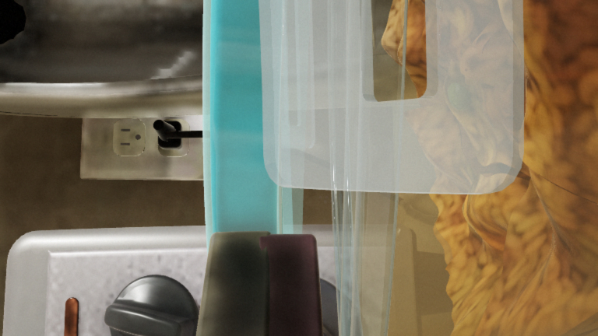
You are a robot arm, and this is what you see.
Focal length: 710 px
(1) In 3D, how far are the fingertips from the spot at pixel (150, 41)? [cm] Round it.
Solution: about 37 centimetres
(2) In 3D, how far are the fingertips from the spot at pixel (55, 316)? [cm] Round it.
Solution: about 24 centimetres
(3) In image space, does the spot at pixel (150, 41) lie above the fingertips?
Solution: yes
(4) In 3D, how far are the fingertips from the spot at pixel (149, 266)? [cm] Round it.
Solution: about 22 centimetres
